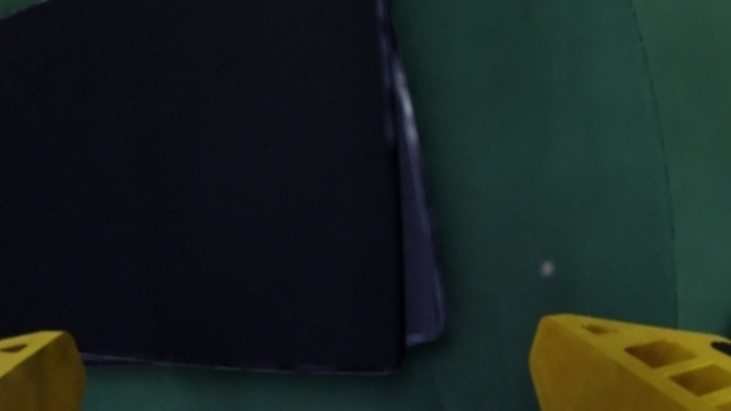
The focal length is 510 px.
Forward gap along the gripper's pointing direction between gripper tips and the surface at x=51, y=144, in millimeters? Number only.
110
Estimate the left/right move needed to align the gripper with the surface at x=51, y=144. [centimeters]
left 10.2
